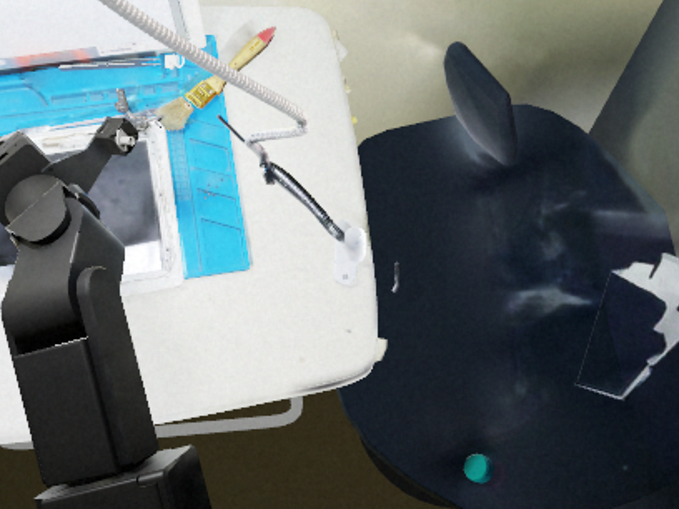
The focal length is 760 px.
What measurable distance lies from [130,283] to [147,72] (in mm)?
250

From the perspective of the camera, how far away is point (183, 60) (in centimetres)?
86.6

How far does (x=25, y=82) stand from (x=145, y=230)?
8.95 inches

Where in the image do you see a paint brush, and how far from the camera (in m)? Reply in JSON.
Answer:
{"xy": [238, 64], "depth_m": 0.864}

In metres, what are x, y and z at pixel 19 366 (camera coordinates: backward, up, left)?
(-0.569, -0.083, 0.236)

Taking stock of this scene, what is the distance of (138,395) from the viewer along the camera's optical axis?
23.10 inches

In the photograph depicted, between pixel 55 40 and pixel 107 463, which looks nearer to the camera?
pixel 107 463

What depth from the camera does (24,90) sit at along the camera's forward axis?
2.826 ft

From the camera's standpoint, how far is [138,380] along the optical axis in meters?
0.59

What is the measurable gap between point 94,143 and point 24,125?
213 millimetres

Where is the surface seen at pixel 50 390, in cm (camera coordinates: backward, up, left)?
(-56.3, -9.9, 21.0)

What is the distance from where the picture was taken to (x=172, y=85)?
867mm

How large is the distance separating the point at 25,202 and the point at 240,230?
235 mm

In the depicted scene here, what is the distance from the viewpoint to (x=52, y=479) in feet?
1.86

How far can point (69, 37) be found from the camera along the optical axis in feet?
2.75

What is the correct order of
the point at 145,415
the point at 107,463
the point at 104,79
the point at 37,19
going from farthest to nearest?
the point at 104,79 → the point at 37,19 → the point at 145,415 → the point at 107,463

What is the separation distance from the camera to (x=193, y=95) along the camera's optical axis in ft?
2.79

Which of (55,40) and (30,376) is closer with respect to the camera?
(30,376)
